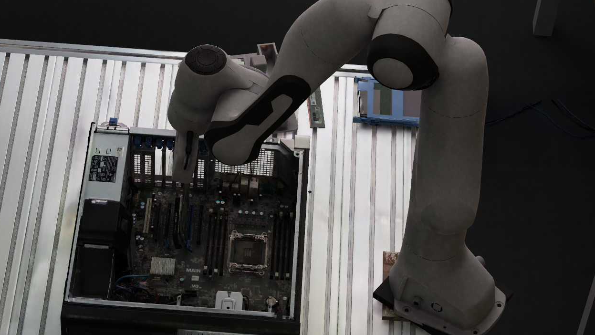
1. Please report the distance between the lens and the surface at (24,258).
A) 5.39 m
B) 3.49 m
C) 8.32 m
B
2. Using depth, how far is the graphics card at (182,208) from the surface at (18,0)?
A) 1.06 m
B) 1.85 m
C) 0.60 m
B
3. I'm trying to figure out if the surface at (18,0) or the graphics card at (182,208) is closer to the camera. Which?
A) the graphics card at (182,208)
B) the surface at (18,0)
A
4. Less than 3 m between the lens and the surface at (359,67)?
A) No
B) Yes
A
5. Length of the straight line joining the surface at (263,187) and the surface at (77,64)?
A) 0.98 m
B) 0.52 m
B
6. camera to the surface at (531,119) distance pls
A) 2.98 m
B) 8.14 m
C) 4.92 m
C
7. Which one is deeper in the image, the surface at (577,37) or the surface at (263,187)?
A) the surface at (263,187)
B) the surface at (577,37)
B
